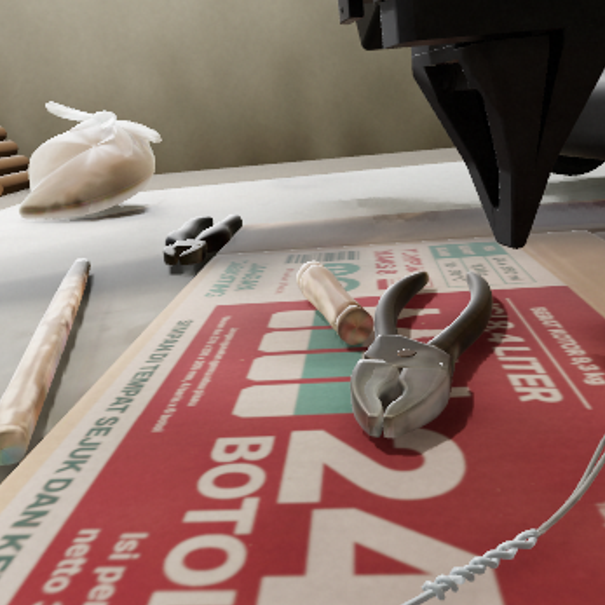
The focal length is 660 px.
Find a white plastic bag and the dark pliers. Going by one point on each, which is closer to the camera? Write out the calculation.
White plastic bag: pixel (115, 152), depth ≈ 73.8 cm
Dark pliers: pixel (419, 384), depth ≈ 19.6 cm
Comparison: 19.6 < 73.8
Closer to the camera: dark pliers
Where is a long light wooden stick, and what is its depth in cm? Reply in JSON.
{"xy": [27, 398], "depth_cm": 22.8}
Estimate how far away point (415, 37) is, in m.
0.193
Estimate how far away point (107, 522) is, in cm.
15.9
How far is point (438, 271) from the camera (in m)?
0.358
